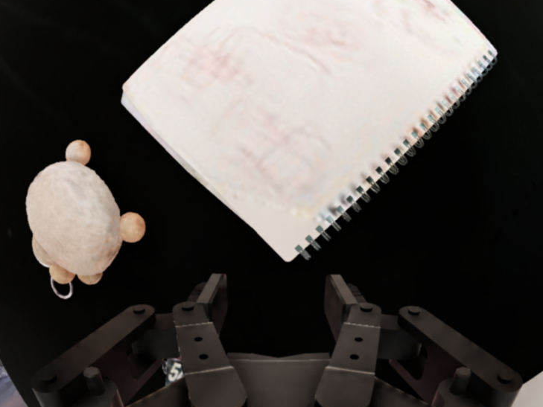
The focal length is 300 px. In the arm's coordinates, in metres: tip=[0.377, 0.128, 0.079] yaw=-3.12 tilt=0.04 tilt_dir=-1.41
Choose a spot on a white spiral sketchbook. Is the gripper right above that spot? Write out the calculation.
White spiral sketchbook: at (382, 65)
Spot straight below the gripper: (276, 277)
Gap right in the image ≈ 0.061 m
Gap up in the image ≈ 0.129 m
Image right, in the arm's axes = (cos(yaw), sin(yaw)) = (cos(-3.12), sin(-3.12)) = (-1.000, -0.022)
Image up, in the arm's axes = (-sin(yaw), cos(yaw)) = (0.022, -1.000)
Move = gap right * image right + gap up * image up = 0.061 * (-1.000, -0.022) + 0.129 * (0.022, -1.000) = (-0.058, -0.130) m
New position = tip + move = (0.377, 0.128) + (-0.058, -0.130) = (0.319, -0.002) m
Distance to move = sqrt((-0.058)^2 + (-0.130)^2) = 0.142 m
Lined up (within 0.02 m)? 0.142 >= 0.02, so no
